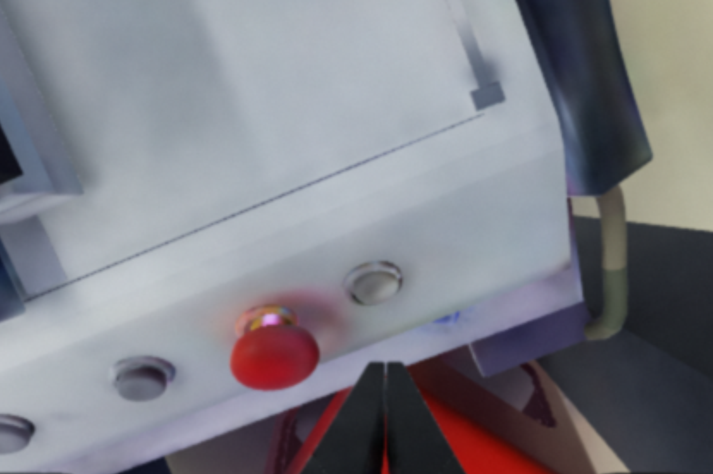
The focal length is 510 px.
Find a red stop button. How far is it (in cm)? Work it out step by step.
Location: (251, 358)
Edge pixels: (247, 386), (301, 328)
Size in the image = sqrt((301 - 247)**2 + (386 - 328)**2) = 79 px
Actual size ~ 2.6 cm
Depth = focal length * actual size / size in the image = 510 * 2.6 / 79 = 16.8 cm
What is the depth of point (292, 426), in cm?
86.9
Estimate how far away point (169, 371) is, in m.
0.173
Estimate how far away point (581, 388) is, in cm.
45.4
